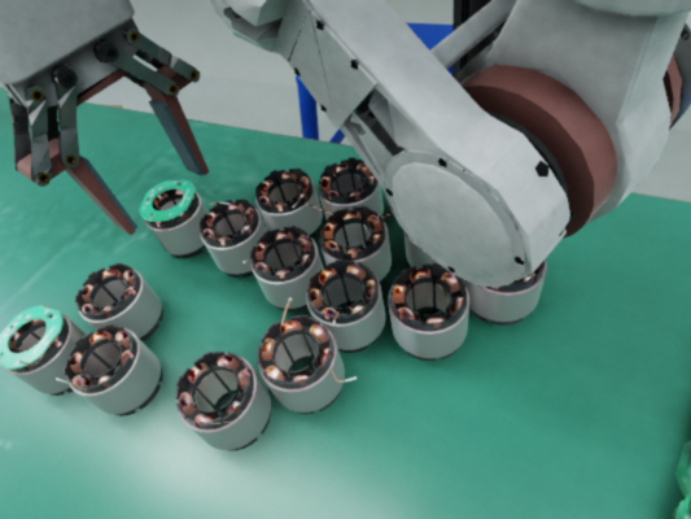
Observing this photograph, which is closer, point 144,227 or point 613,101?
point 613,101

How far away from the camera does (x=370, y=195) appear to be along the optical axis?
325 millimetres

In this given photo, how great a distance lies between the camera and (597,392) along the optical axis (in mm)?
254

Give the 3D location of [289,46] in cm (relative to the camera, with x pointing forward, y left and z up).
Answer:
(16.4, 2.0, 7.5)

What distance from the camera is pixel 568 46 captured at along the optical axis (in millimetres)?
142

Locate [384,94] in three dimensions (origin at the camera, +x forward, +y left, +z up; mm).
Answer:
(146, -12, 51)

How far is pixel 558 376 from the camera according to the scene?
26.2 cm

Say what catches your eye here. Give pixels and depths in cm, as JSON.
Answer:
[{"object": "stator", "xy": [411, 288], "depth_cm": 27.3}]

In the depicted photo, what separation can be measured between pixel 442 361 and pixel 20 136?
0.920 feet

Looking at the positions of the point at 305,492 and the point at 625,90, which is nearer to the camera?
the point at 625,90

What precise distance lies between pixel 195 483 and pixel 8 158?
45.3cm

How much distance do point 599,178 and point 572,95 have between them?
0.028 m

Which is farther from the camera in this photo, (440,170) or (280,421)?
(280,421)

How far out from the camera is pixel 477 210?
0.148 m

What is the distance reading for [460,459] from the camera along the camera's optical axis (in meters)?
0.242

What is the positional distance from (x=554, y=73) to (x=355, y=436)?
19.8 cm

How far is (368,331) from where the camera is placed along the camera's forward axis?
0.901ft

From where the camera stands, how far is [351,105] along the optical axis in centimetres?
16.1
